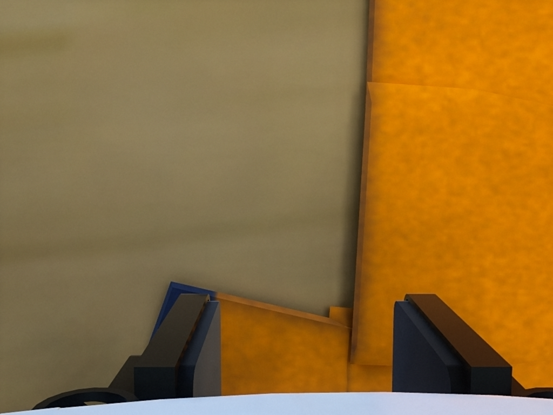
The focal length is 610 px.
From this vantage point, how far off is the spot at (317,343)? Measure in inches. The camera sees the spot at (317,343) at a depth of 6.8 in.
In this picture, how far from the camera is the spot at (371,339)? Measure in inches. The camera is separated from the spot at (371,339) by 6.7 in.
Need depth of the spot at (454,57) from the camera. Measure in inches. In this image, the depth of the spot at (454,57) is roughly 6.7 in.
Is the camera more than 12 in away from the spot at (118,261)? (Y/N) N.
Say the depth of the spot at (439,82). Measure in inches. Measured from the camera, the spot at (439,82) is 6.7 in away.
Please report the distance between the lens and the spot at (314,177). Measure in inches. In this image, the depth of the spot at (314,177) is roughly 6.9 in.
what is distance of the spot at (187,186) to the camera
Measure in inches. The distance from the camera to the spot at (187,186) is 6.9 in.
